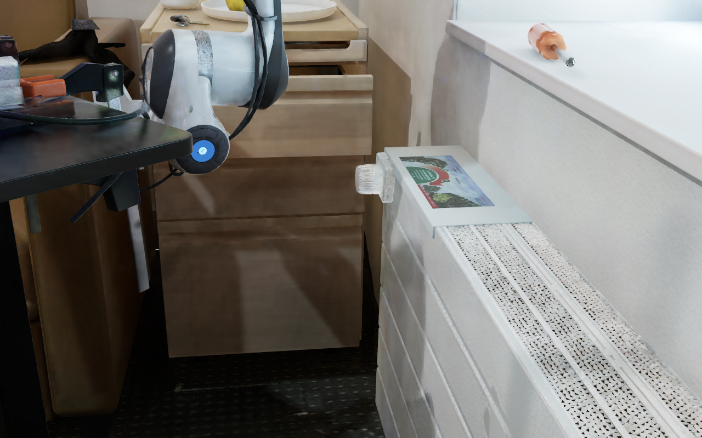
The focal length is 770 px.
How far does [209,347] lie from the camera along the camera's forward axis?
5.063 ft

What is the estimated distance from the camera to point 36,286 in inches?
50.91

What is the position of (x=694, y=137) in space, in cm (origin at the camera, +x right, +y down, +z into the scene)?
(25.4, -6.0, 57.1)

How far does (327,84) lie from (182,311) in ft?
1.779

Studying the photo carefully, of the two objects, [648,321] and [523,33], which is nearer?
[648,321]

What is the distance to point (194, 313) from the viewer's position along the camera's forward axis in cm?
151.0

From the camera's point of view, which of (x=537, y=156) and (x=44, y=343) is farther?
(x=44, y=343)

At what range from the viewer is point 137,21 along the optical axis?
6.587 feet

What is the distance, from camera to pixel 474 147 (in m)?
1.078

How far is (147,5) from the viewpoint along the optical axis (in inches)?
78.60

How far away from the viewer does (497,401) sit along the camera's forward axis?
657mm

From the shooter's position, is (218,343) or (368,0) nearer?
(218,343)

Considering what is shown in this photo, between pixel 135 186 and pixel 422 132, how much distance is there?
2.183 feet

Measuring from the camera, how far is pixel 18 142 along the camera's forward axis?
2.215 ft

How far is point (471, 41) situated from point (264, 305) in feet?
2.355

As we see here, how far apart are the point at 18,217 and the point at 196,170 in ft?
1.668

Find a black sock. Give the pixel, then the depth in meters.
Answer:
[74,40], 1.265 meters

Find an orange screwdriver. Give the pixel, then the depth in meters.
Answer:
(548, 46), 0.850 meters

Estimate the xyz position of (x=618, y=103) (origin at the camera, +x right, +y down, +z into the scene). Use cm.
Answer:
(23.2, -10.1, 67.1)
